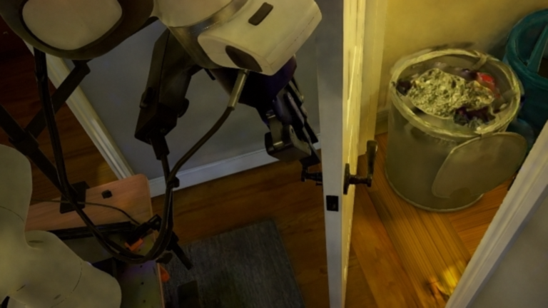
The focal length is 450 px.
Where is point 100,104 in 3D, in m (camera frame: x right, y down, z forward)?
(-0.611, -0.175, 1.583)

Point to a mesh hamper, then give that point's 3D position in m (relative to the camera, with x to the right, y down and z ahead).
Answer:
(456,183), at (0.688, 0.112, 1.690)

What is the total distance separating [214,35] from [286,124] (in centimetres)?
14.0

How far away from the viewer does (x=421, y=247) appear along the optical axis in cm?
176.5

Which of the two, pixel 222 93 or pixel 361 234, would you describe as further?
pixel 361 234

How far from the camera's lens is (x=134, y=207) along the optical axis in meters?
1.074

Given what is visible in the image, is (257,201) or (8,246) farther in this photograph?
(257,201)

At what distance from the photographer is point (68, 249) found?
758 mm

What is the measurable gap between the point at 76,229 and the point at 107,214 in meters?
0.075

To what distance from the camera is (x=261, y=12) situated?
33.1 cm

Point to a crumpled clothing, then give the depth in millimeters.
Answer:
[442,88], 1667 millimeters

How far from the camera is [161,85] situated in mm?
386

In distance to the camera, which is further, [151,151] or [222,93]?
[151,151]

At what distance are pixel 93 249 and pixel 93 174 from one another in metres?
1.268

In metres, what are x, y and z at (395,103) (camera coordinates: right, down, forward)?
(0.443, -0.183, 1.632)

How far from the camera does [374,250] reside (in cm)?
177.7

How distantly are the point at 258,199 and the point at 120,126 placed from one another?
66.6 centimetres

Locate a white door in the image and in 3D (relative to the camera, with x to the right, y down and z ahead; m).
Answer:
[342,163], at (0.117, 0.017, 0.771)

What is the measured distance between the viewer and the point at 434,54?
173.5 centimetres

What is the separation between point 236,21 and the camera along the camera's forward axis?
33.5cm
